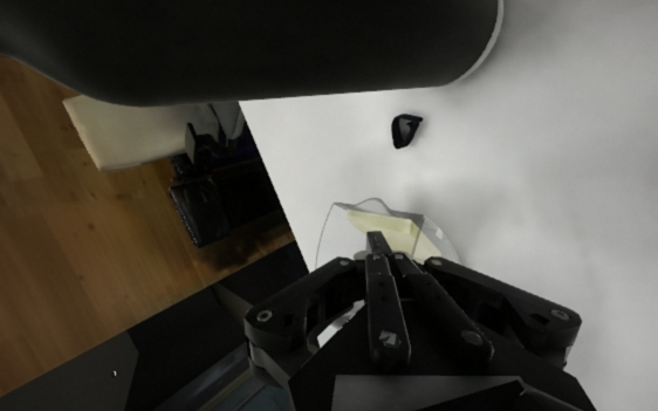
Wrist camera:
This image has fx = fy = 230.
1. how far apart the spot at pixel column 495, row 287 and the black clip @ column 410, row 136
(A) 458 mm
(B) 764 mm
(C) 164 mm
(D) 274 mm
C
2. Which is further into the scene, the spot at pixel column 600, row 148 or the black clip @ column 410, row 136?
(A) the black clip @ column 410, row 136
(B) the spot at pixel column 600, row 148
A
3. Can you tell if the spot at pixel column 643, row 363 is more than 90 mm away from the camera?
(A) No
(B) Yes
B
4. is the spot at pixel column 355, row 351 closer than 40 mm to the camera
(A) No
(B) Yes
A
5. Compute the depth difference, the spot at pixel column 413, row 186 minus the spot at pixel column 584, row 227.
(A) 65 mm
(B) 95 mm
B
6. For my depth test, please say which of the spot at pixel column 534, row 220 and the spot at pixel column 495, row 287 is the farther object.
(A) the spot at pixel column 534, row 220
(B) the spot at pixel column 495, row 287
A
